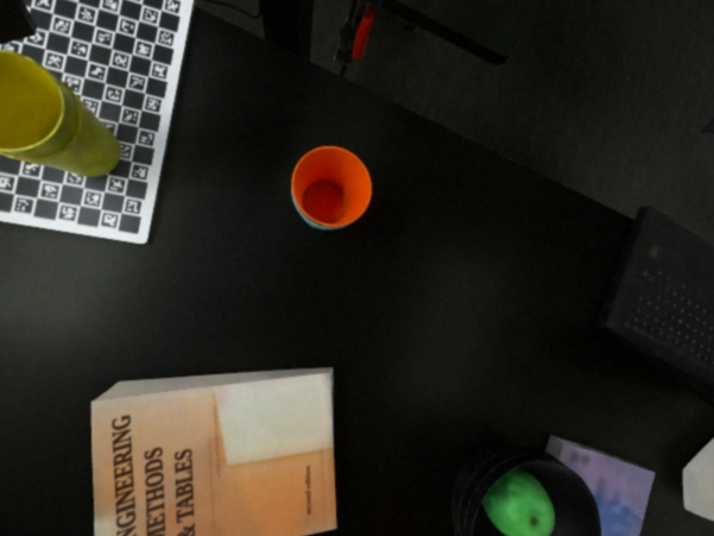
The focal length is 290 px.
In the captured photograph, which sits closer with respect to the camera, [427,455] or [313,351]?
[313,351]

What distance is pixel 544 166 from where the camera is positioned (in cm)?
133.9

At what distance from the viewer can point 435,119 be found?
3.994ft

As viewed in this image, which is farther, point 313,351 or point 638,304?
point 638,304

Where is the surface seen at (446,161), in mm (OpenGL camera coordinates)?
(128, 155, -416)

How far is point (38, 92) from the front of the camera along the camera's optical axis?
0.255 meters

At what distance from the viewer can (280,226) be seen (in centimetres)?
36.6

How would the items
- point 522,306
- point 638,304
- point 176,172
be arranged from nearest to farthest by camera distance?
point 176,172 → point 522,306 → point 638,304

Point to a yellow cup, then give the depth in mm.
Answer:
(98, 156), 282 mm

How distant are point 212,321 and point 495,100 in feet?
4.818

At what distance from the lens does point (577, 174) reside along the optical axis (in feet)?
4.528

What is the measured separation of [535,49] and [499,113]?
1.212 feet

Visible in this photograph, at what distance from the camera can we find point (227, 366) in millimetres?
352

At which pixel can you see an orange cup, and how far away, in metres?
[317, 189], 0.353 metres

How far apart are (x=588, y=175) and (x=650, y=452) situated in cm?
132.2

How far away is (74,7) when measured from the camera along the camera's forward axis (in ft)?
1.015

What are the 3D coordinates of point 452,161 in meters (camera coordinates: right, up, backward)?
(0.137, 0.155, -0.418)

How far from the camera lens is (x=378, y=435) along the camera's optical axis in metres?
0.395

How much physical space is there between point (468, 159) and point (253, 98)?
30.6 centimetres
